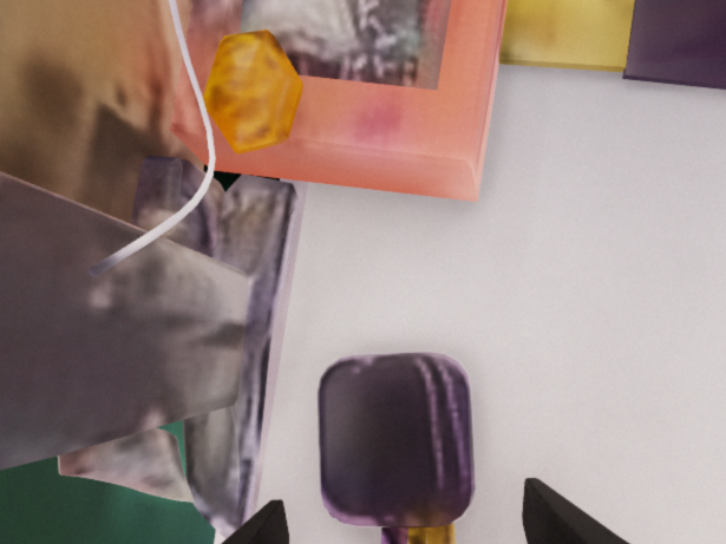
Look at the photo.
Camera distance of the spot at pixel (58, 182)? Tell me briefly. The distance from the camera to the spot at pixel (58, 182) is 10.6 centimetres.
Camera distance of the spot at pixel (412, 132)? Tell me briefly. The distance from the camera to the spot at pixel (412, 132) is 11.2 centimetres.
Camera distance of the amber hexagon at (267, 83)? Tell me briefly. The distance from the camera to the amber hexagon at (267, 83) is 11.5 centimetres.
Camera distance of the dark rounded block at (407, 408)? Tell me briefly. The distance from the camera to the dark rounded block at (407, 408) is 11.2 centimetres.
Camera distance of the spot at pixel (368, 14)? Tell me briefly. The distance from the camera to the spot at pixel (368, 14) is 12.4 centimetres.
